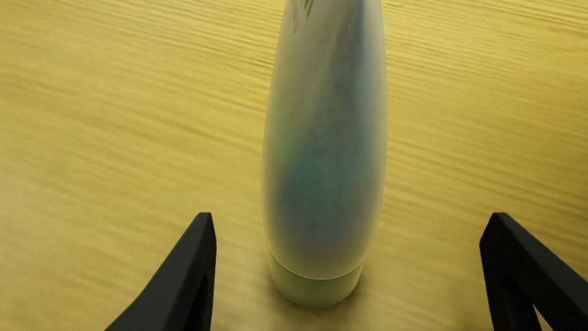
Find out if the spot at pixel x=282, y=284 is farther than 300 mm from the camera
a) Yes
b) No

b

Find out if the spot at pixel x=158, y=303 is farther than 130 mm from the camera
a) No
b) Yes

a

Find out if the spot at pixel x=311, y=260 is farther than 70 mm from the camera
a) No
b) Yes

b

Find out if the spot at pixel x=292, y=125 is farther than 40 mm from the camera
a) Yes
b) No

a

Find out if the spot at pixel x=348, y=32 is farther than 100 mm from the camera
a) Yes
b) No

b

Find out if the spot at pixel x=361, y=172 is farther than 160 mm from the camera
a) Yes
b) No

b

